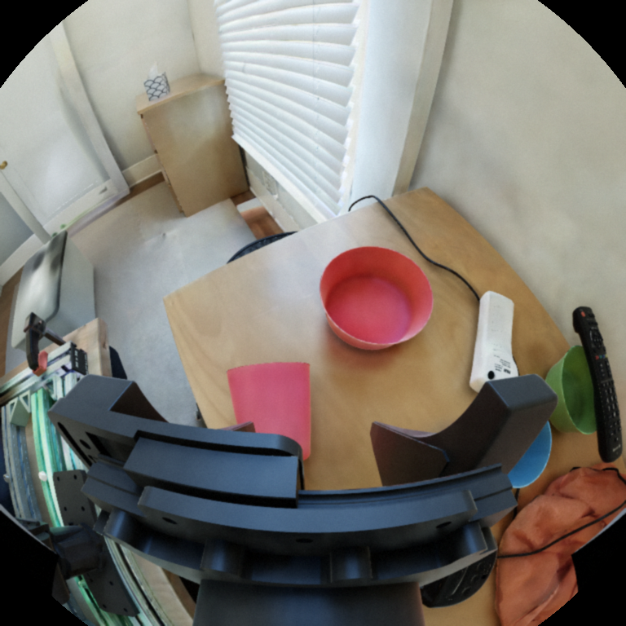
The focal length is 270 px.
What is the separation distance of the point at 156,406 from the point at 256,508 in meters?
1.199

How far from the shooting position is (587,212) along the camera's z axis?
194mm

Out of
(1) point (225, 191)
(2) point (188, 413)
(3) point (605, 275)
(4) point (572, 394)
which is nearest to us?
(3) point (605, 275)

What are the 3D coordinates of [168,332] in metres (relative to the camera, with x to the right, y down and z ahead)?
(-0.677, 0.090, 1.115)

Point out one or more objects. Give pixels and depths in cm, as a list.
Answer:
- red bowl (378, 303): 30.7 cm
- white remote (483, 367): 23.6 cm
- black remote (587, 317): 22.0 cm
- tissue box (156, 88): 82.7 cm

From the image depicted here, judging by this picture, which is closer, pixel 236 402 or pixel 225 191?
pixel 236 402

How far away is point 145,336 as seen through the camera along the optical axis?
43.43 inches

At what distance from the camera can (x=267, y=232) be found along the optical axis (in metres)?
1.397

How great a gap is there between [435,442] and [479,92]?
1.475ft

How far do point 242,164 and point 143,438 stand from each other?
169.7 centimetres

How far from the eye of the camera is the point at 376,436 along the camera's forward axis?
13.7cm

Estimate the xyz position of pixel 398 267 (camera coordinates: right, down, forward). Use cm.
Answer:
(10.0, -5.3, 29.7)

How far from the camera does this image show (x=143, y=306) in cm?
118.1

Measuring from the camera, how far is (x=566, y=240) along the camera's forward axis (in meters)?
0.245

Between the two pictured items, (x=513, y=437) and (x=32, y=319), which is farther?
(x=32, y=319)

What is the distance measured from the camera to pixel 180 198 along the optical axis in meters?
1.342

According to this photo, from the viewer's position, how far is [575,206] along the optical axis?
0.208 metres

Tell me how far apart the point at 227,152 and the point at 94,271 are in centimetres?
114.0
